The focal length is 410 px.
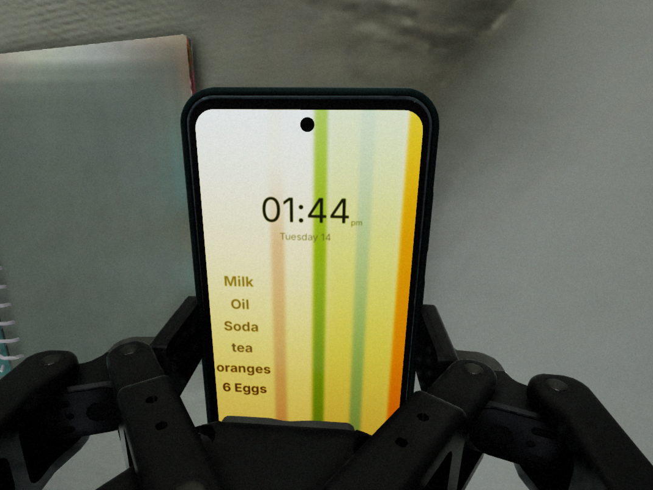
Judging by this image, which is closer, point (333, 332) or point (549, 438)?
point (549, 438)

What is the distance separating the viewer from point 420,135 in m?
0.126

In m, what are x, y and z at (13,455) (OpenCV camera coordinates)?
(-0.069, 0.046, 0.089)

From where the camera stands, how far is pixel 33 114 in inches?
7.79

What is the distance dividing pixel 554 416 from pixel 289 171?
0.095m

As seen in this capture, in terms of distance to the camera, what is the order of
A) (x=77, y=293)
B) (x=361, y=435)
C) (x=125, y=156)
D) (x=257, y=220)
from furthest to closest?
(x=77, y=293)
(x=125, y=156)
(x=257, y=220)
(x=361, y=435)

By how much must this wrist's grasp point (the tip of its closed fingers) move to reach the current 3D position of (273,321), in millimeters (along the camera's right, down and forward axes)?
(-13, 1, -20)

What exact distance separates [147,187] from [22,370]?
0.124 metres

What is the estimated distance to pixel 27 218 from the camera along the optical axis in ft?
0.701

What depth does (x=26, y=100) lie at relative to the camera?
0.196 m

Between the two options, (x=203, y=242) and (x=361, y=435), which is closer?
(x=361, y=435)

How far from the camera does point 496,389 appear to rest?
0.108 metres

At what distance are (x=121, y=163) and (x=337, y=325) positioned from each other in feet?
0.460

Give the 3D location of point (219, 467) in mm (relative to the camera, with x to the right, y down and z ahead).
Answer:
(-21, 43, 79)

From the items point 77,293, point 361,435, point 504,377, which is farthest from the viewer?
point 77,293

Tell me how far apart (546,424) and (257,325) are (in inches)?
3.62

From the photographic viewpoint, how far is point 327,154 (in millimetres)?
128

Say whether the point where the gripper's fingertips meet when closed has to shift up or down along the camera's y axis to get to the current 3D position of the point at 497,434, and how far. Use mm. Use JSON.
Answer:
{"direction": "down", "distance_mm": 21}

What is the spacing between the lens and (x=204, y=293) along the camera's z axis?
14.5 cm

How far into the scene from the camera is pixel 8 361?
241 mm

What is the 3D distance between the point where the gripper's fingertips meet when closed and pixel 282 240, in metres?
0.042

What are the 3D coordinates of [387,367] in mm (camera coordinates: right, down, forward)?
(22, 45, 152)

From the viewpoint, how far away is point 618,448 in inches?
3.29

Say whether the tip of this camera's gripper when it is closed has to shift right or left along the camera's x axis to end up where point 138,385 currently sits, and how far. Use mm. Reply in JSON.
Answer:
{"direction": "left", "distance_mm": 36}

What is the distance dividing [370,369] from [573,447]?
0.074 metres

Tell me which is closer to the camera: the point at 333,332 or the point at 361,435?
the point at 361,435

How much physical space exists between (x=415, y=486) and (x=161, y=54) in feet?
0.649
